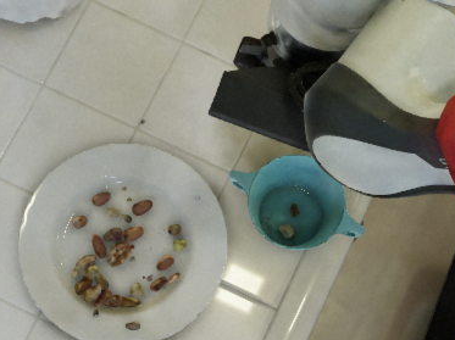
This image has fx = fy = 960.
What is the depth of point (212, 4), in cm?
106.5
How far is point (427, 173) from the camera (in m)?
0.595
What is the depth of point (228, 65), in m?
1.049
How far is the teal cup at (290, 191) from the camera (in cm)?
96.0
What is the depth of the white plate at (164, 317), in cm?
96.5
